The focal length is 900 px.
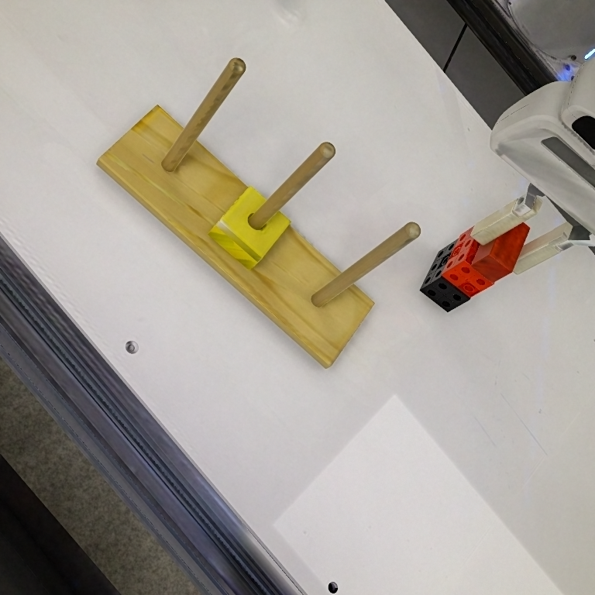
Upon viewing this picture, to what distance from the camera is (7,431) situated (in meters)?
1.66

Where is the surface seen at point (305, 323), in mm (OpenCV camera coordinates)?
(7, 24, 822)

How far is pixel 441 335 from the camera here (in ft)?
3.00

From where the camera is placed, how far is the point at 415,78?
102.4 cm

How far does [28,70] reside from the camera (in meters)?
0.81

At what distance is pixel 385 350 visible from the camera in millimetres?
875

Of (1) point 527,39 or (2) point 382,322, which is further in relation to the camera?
(1) point 527,39

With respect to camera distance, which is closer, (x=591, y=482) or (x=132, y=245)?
(x=132, y=245)

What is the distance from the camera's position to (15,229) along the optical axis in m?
0.75

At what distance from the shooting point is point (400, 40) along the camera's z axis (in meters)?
1.03

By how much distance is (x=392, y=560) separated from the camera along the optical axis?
0.80 metres

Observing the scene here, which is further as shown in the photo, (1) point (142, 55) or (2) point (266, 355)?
(1) point (142, 55)

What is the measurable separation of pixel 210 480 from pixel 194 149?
30.2cm

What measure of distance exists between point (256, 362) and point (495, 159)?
0.41 meters

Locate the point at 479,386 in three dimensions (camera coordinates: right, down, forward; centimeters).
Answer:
(18.4, 9.1, 91.2)

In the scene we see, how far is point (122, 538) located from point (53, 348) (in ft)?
3.41

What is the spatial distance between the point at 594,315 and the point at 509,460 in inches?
8.95
